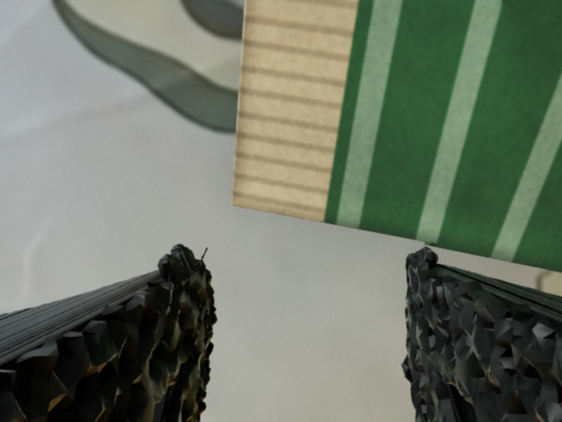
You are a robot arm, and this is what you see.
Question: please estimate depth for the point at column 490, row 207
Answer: Approximately 15.6 centimetres.

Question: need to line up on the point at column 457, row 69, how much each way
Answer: 4.3 centimetres right and 2.7 centimetres up should do it.

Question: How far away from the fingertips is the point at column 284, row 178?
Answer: The point at column 284, row 178 is 8.4 centimetres away.

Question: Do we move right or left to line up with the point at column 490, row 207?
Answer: Right.

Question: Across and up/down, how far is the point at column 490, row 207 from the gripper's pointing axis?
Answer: To line the gripper up with the point at column 490, row 207 in its own frame, it should move 5.8 centimetres right and 1.4 centimetres down.

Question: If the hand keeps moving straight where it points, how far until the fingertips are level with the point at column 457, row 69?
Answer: About 7.3 centimetres.

